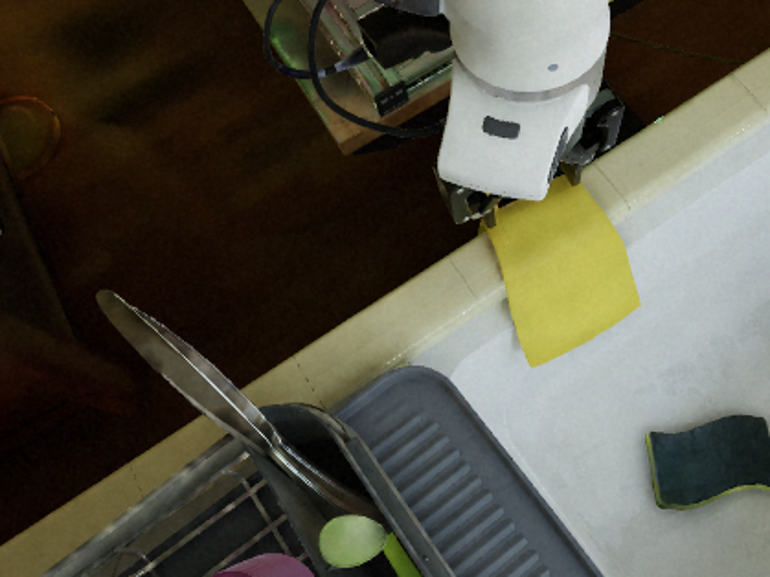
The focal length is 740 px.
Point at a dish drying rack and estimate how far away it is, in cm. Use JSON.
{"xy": [162, 502], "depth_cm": 50.6}
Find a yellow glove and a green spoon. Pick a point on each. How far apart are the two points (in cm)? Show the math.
Yellow glove: at (583, 293), depth ≈ 64.2 cm
Green spoon: at (353, 541), depth ≈ 42.6 cm
Gap in the image plane ≈ 22.0 cm
Depth gap = 64.2 - 42.6 = 21.6 cm
Total distance = √(gap in the image plane² + depth gap²) = √(22.0² + 21.6²) = 30.8 cm
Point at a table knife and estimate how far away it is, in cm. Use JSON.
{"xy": [195, 394], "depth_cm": 42.9}
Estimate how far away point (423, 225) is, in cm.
166.9
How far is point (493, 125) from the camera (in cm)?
40.7
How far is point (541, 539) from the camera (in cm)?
52.1
